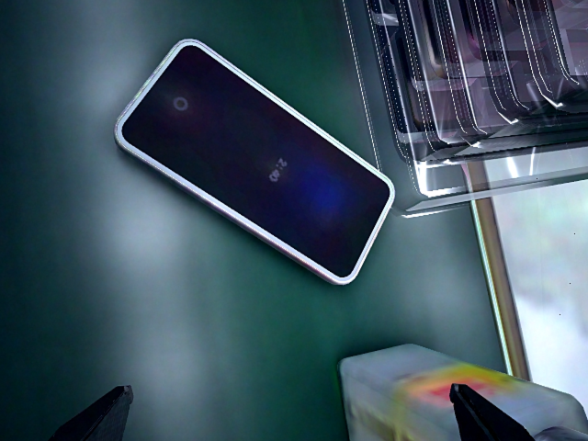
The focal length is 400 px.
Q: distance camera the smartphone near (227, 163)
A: Approximately 8.6 in.
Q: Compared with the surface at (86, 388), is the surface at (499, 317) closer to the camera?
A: no
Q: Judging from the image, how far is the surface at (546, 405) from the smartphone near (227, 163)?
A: My estimate is 7.0 in.
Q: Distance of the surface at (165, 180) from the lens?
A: Close to 8.5 in.
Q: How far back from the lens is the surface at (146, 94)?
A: Estimated at 8.2 in.
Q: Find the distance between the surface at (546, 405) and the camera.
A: That's 5.9 in.
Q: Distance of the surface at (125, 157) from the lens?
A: Estimated at 8.3 in.
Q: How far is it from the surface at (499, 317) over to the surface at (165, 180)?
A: Straight line: 9.4 in.
